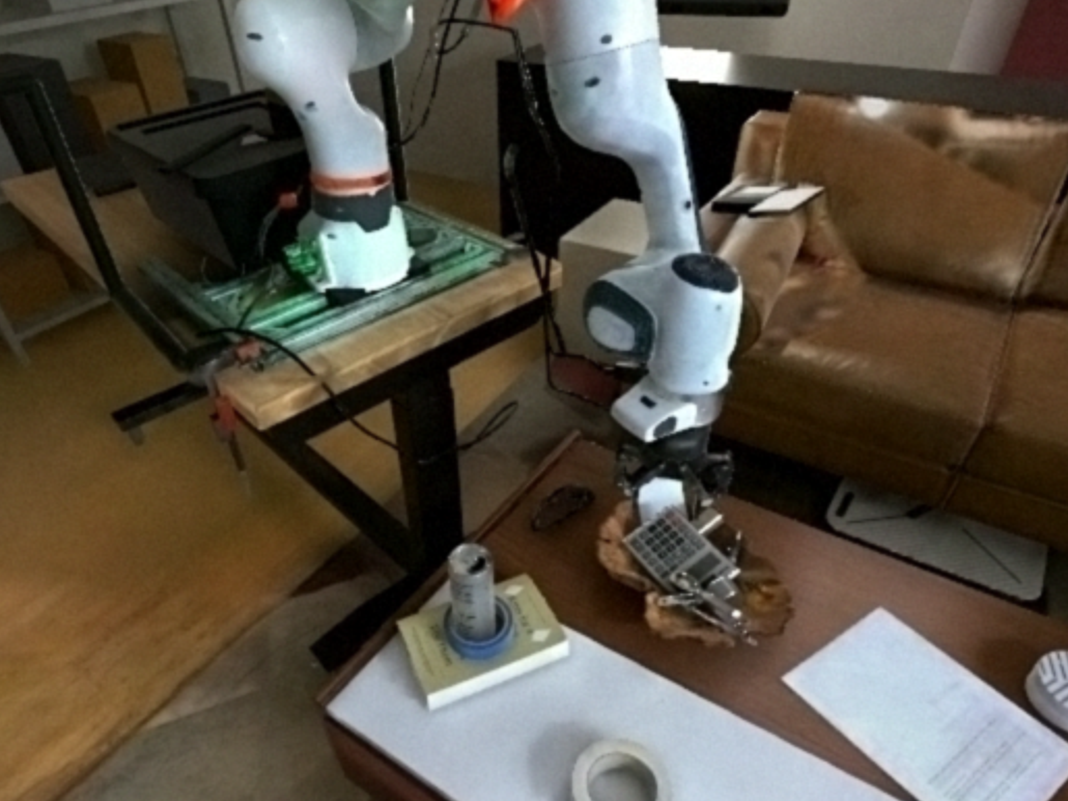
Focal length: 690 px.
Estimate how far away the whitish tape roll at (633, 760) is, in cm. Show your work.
Physical size ~ 11.7 cm
Edge pixels: (570, 794), (673, 794)
Size in pixels = 673 - 570 = 103 px
Distance from the camera = focal length * physical size / size in pixels = 690 * 11.7 / 103 = 78.4 cm
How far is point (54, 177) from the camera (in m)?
1.60
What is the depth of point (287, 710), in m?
1.39
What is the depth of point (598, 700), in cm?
92.8
